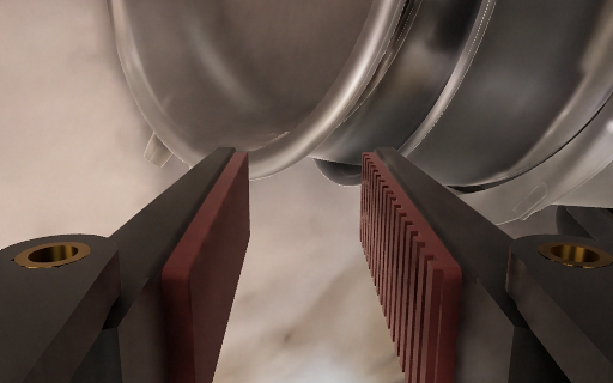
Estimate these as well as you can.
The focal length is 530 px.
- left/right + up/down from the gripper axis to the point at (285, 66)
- left: 0.9 centimetres, up: 2.5 centimetres
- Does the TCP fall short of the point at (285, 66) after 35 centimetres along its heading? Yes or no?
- no
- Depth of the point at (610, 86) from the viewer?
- 20.2 centimetres
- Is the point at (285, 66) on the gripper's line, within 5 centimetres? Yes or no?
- yes
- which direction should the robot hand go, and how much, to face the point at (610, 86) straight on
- right: 11.6 centimetres, up: 2.0 centimetres
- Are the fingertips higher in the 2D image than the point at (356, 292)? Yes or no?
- yes
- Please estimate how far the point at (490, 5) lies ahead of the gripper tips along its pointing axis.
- 5.5 centimetres
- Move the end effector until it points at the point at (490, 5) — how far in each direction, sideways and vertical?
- right: 5.9 centimetres, up: 4.7 centimetres
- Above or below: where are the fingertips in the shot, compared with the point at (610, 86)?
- below
